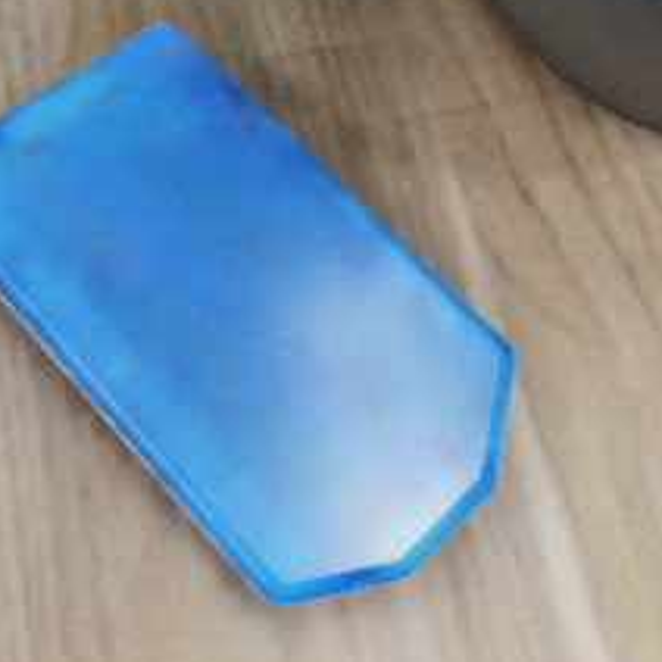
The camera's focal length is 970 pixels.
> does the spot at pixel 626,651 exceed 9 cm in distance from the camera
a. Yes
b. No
a
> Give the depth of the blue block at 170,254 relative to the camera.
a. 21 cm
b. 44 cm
a
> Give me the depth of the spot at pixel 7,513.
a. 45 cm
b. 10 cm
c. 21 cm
c
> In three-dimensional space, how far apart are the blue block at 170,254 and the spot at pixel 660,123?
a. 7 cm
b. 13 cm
b
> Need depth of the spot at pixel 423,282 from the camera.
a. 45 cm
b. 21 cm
b
